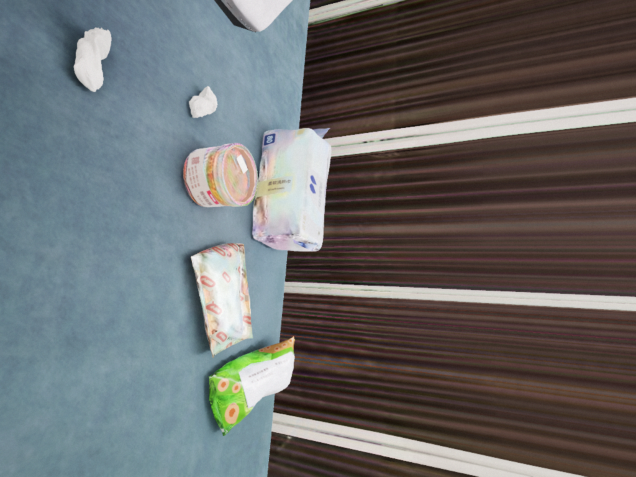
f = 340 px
1. What's the additional depth of the bag at 226,385 compared with the paper scrap at 96,48, in cm? Just the number.
17.7
2. At what distance from the camera does the round container at 208,194 appear, in cm? Just the number.
45.1
3. Length of the straight line joining the round container at 208,194 and the packet at 226,290, in cm? Just the number.
13.5
